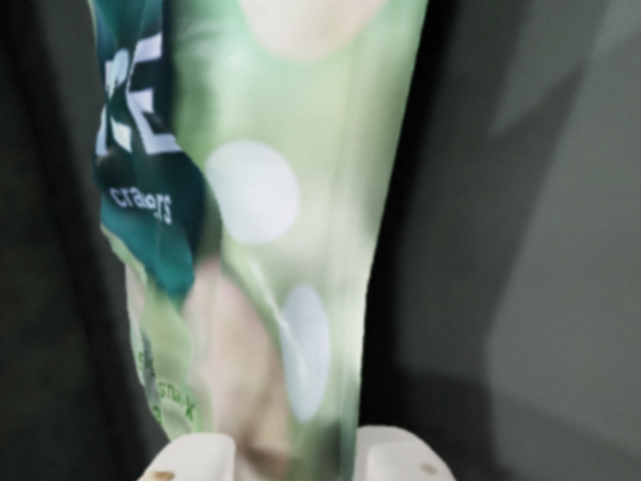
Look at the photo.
<question>Distance from camera: which is greater, the spot at (517,129) or the spot at (268,457)?</question>
<answer>The spot at (268,457).</answer>
<question>How far is the spot at (286,58) to the spot at (566,398)? No need to be exact.</question>
<answer>Approximately 7cm.</answer>
<question>Who's farther from the camera here, the spot at (124,449) or the spot at (566,398)?</question>
<answer>The spot at (124,449).</answer>
<question>Straight-line distance, the spot at (268,457) to the spot at (353,359)? No need to be exact.</question>
<answer>Approximately 3cm.</answer>
<question>Now determine: the spot at (353,359) or the spot at (356,17), which is farther from the camera?</question>
<answer>The spot at (353,359).</answer>
